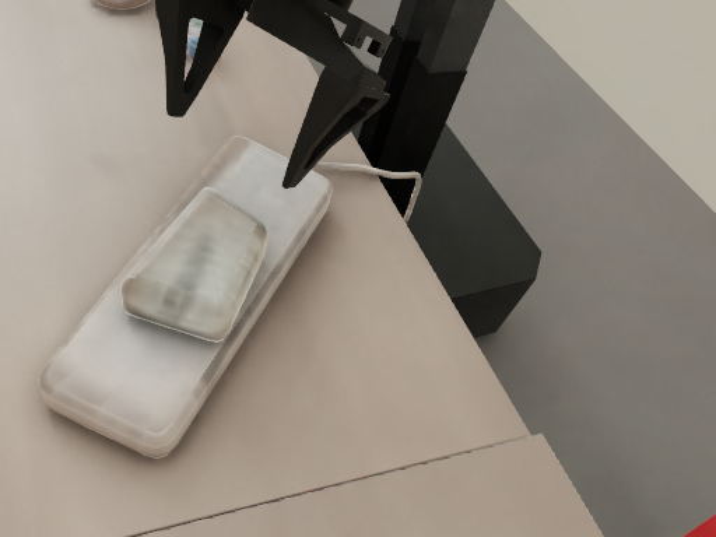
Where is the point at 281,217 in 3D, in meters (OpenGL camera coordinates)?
(-0.056, 0.038, -0.432)

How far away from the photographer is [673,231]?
1882 mm

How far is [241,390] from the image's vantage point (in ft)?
1.209

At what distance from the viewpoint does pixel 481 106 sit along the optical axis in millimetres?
2079

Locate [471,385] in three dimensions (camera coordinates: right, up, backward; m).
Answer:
(0.080, -0.082, -0.413)

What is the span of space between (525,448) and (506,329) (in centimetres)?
109.2

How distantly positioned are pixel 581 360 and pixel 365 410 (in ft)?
3.956

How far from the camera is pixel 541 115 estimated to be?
214.2 cm

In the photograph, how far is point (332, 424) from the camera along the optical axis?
369 millimetres

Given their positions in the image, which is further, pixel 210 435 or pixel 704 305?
pixel 704 305

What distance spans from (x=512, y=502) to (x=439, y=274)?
82.3 centimetres

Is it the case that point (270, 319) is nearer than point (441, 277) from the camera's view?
Yes

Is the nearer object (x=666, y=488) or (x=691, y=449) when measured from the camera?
(x=666, y=488)

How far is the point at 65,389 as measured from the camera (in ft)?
1.032

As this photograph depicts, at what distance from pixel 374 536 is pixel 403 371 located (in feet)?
0.367

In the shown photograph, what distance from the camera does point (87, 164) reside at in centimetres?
45.7

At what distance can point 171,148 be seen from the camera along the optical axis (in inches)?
19.29
